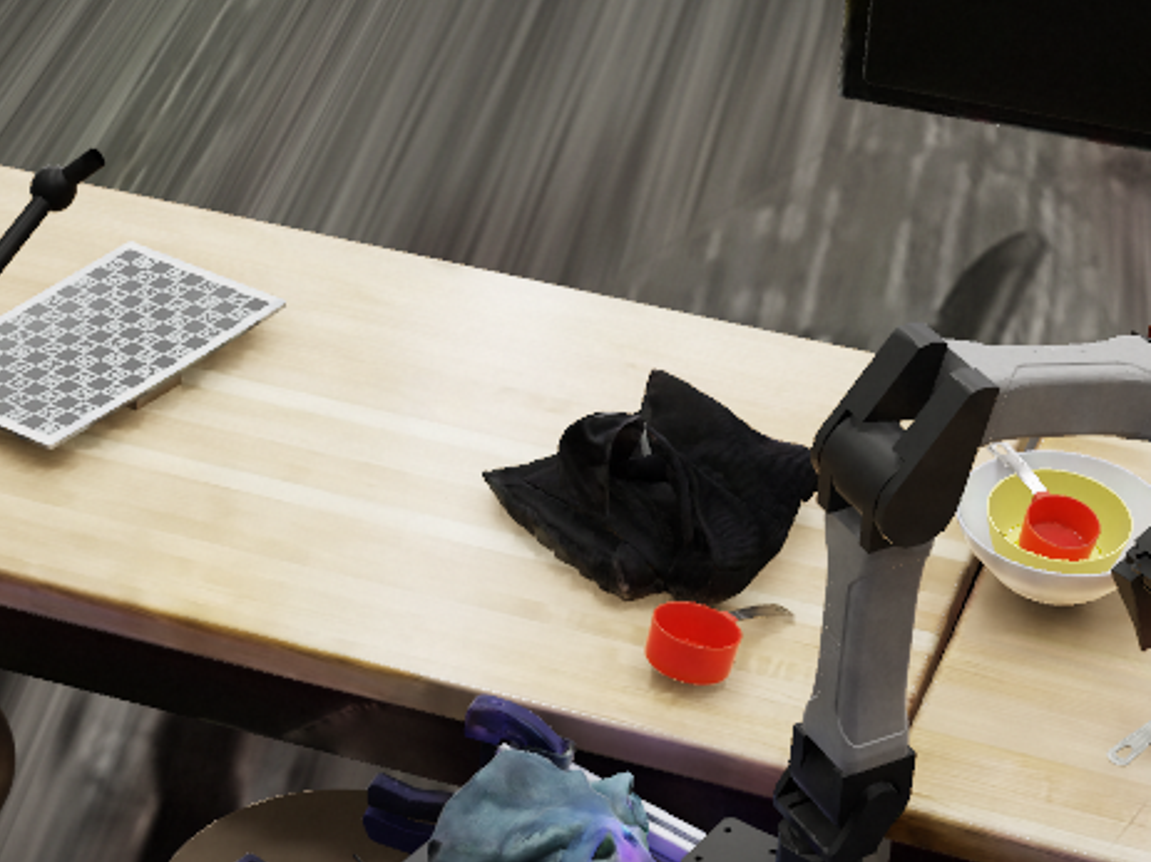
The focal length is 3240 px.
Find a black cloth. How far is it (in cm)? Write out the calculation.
Pixel: (605, 493)
Edge pixels: (562, 432), (772, 558)
Apparent size = sqrt((772 - 562)**2 + (558 - 432)**2) = 245 px
Physical size ~ 20.3 cm
Depth = focal length * physical size / apparent size = 3240 * 20.3 / 245 = 268.5 cm
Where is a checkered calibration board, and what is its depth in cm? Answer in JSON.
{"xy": [162, 301], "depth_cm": 296.4}
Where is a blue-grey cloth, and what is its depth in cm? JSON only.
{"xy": [530, 840], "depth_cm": 236.1}
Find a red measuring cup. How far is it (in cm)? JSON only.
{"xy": [1050, 527], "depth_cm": 268.0}
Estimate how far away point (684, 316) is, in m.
3.02
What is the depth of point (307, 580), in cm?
266.3
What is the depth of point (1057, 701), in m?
2.56
